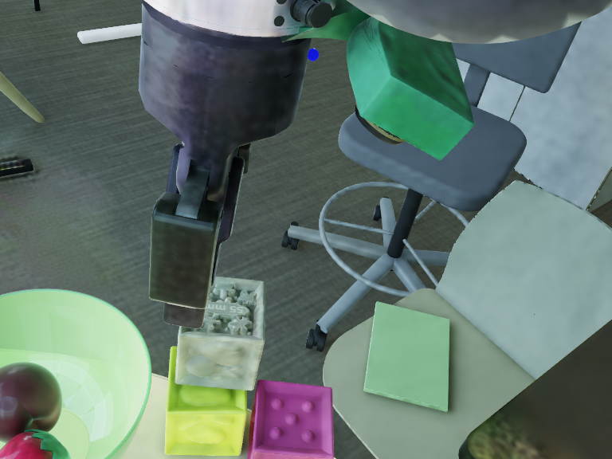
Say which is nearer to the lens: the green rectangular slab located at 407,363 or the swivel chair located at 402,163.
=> the green rectangular slab
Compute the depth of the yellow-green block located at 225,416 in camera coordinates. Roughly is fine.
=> 0.4 m
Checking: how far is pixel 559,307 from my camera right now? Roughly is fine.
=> 1.3 m
